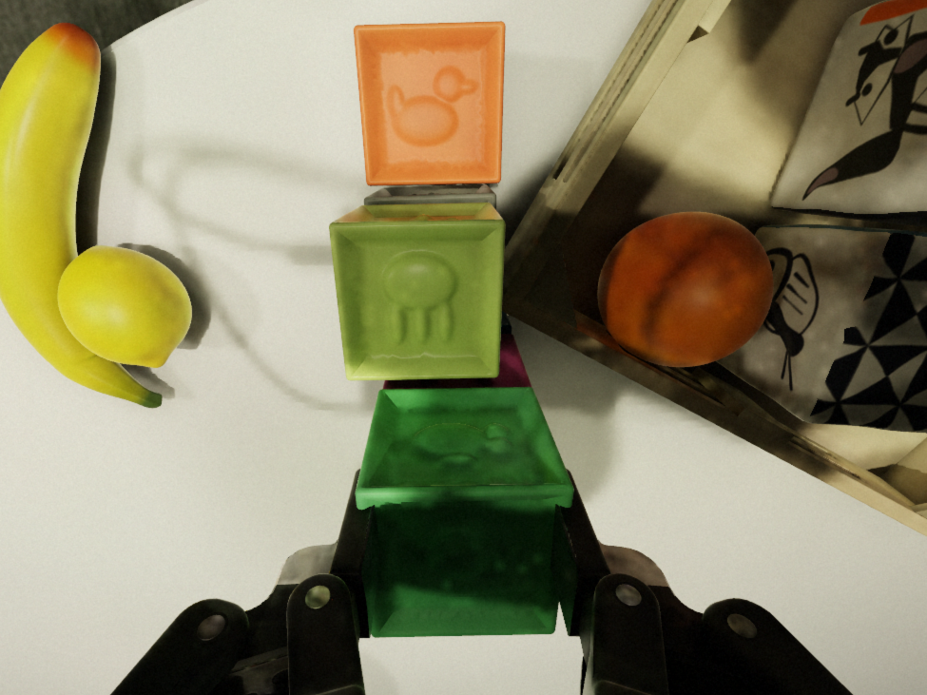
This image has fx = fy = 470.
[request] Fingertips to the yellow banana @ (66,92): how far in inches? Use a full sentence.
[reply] The yellow banana @ (66,92) lies roughly 9.2 in from the fingertips.
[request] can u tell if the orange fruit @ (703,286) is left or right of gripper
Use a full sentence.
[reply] To reach the orange fruit @ (703,286), the hand has to go right.
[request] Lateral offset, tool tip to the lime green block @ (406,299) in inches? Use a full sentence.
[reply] Lining my fingers up with the lime green block @ (406,299) takes a sideways move of 0.7 in left.
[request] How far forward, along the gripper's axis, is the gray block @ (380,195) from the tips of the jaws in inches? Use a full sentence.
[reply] The approach depth from the fingertips to the gray block @ (380,195) is about 4.5 in.
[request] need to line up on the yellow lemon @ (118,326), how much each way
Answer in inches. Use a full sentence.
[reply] Relative to where the gripper currently aims, the yellow lemon @ (118,326) lies 6.1 in left and 0.6 in up.
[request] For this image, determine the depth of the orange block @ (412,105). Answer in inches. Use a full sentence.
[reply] The camera sees the orange block @ (412,105) at a depth of 7.0 in.
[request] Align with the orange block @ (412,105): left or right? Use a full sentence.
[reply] In the photo, the orange block @ (412,105) is found to the left of the gripper.
